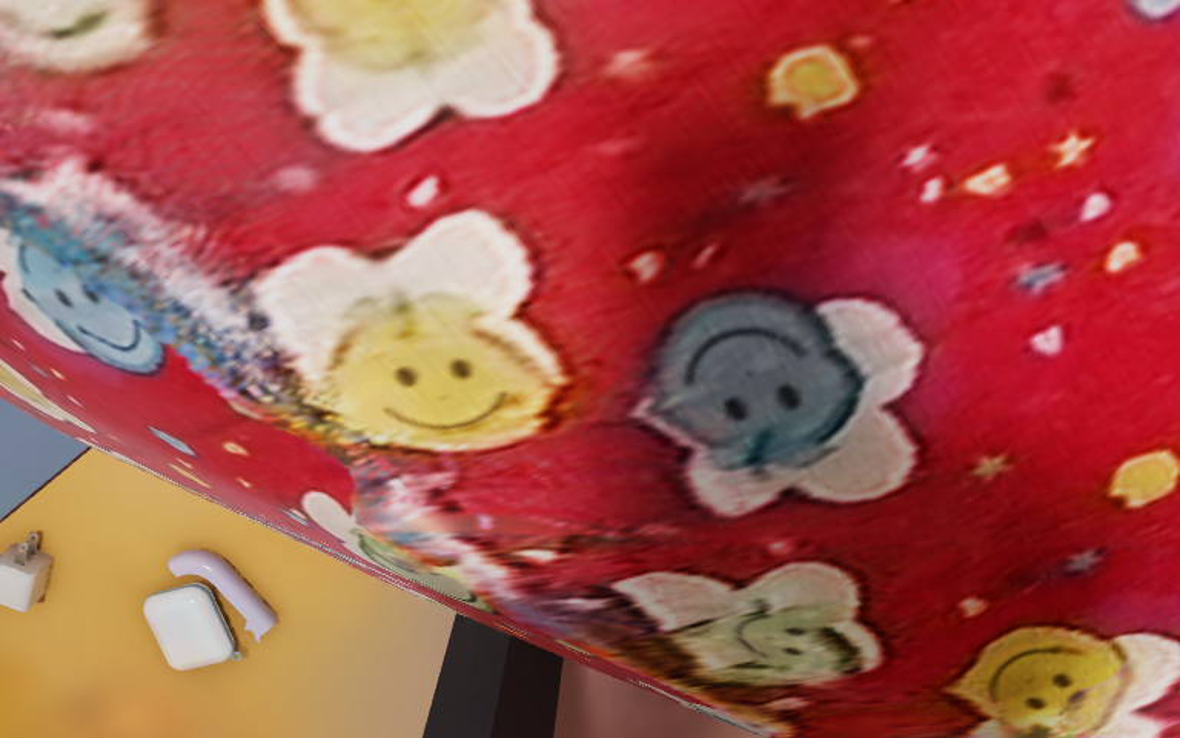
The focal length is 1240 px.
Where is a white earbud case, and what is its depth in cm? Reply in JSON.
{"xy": [198, 618], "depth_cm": 76.0}
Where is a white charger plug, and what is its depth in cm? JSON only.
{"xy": [26, 577], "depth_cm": 75.5}
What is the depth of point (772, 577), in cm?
19.4
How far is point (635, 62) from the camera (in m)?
0.153
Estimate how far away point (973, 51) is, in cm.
14.9
